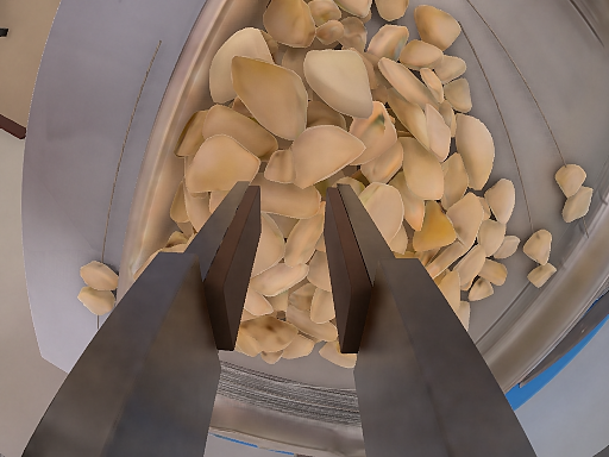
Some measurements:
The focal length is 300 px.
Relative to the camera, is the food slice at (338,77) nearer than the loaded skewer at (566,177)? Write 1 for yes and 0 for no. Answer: 1
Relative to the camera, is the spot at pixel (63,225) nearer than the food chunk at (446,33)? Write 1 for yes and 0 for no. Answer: 0
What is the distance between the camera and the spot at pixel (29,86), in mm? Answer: 766 millimeters
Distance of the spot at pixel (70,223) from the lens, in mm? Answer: 205 millimeters
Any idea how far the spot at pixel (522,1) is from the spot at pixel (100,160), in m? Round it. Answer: 0.33 meters
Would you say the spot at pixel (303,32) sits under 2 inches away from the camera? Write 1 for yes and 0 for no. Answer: 0
